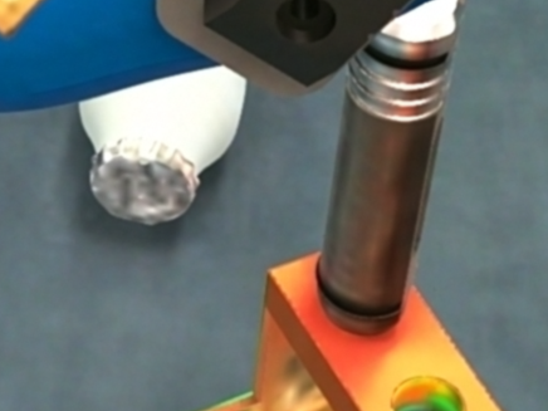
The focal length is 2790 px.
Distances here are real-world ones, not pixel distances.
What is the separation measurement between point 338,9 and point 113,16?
28 mm

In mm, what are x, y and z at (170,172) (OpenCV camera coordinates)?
(-23, -7, 617)

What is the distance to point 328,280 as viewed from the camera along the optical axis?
0.49 metres

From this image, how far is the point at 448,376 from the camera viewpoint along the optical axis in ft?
1.61

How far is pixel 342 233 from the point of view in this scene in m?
0.47

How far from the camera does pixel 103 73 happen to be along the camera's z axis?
307mm

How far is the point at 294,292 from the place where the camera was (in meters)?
0.50

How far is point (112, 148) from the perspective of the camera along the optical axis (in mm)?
618

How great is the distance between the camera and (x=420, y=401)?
495 mm

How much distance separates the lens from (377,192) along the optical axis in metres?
0.46

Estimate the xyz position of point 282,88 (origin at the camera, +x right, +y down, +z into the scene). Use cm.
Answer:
(0.1, -1.3, 30.6)

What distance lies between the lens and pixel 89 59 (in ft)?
1.00

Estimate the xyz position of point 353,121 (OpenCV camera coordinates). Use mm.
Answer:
(13, -14, 455)
